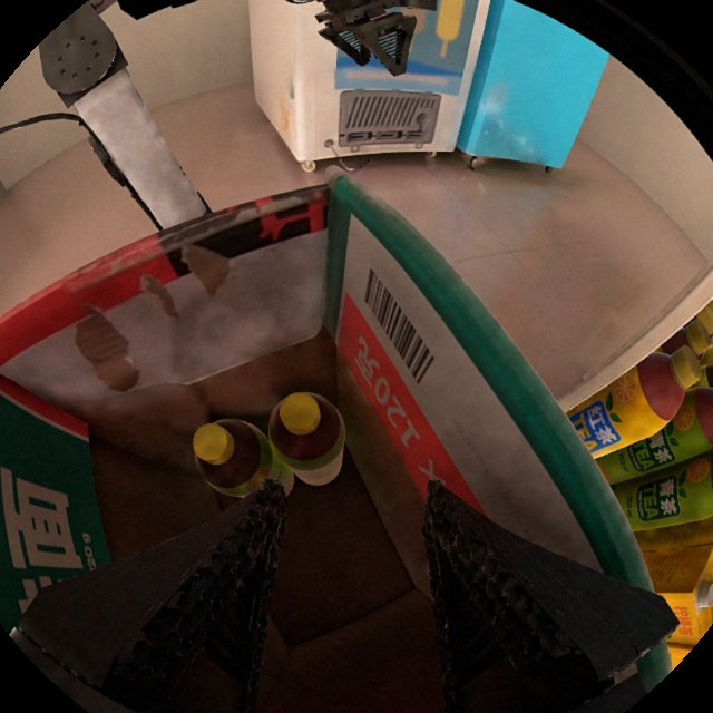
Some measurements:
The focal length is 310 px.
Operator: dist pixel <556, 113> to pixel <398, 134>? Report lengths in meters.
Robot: 0.723 m.
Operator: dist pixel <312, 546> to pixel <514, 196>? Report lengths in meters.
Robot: 1.193 m.
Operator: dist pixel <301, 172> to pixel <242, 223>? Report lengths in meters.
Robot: 0.944 m.
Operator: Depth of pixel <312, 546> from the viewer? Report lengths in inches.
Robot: 15.0 in.
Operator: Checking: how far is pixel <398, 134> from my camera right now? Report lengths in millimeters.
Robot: 795 mm.
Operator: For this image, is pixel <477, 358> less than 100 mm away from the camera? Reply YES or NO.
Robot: YES.
